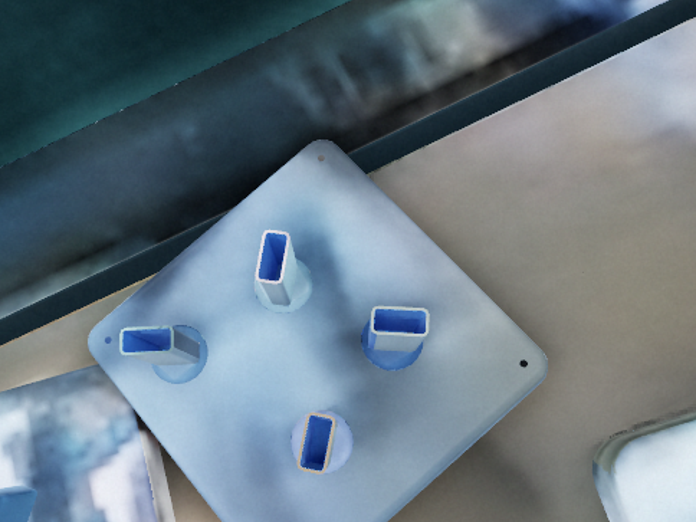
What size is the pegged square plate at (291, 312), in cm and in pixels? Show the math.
Actual size: about 13.3 cm
Edge pixels: (185, 474), (438, 246)
Apparent size = sqrt((438 - 185)^2 + (474 - 246)^2) = 341 px
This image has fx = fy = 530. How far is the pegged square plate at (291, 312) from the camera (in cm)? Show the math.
Distance = focal length * actual size / apparent size = 530 * 13.3 / 341 = 20.7 cm
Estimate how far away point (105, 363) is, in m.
0.21
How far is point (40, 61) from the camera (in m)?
0.27
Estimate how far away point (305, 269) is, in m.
0.21
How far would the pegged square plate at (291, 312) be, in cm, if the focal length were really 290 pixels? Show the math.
Distance = focal length * actual size / apparent size = 290 * 13.3 / 341 = 11.3 cm
